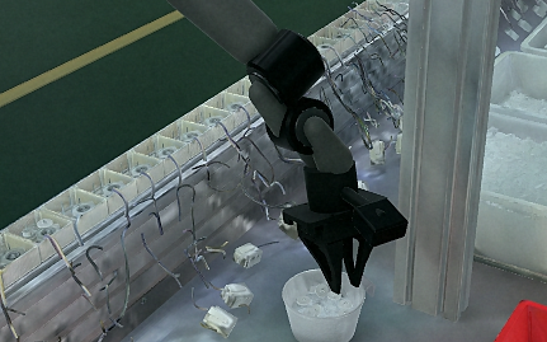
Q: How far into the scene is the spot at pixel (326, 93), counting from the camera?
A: 130.1cm
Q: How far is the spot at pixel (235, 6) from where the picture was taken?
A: 87.8cm
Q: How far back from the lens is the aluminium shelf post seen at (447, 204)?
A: 95.7cm
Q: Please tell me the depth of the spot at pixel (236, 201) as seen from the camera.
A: 114.6cm
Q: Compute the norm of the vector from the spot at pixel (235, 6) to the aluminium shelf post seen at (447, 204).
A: 31.4cm
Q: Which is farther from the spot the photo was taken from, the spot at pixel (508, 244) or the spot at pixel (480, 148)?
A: the spot at pixel (508, 244)
